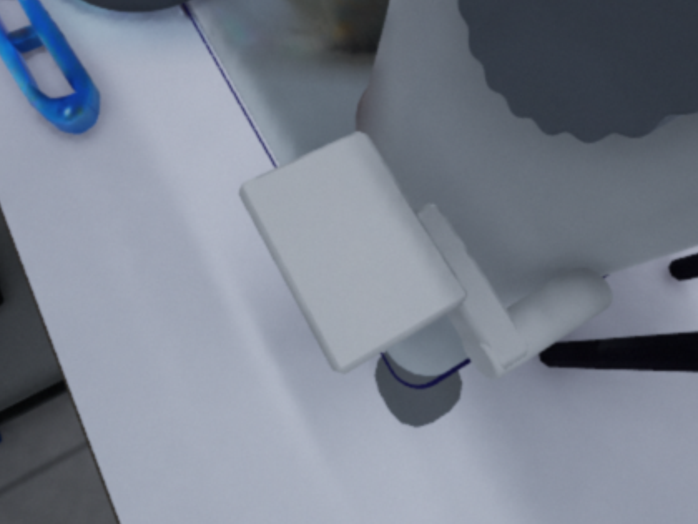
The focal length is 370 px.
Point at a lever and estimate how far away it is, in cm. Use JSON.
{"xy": [374, 295], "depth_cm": 7.8}
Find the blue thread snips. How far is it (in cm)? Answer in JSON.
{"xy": [17, 42], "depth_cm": 16.4}
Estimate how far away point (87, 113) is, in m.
0.16
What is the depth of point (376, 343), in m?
0.08
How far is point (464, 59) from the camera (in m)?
0.09
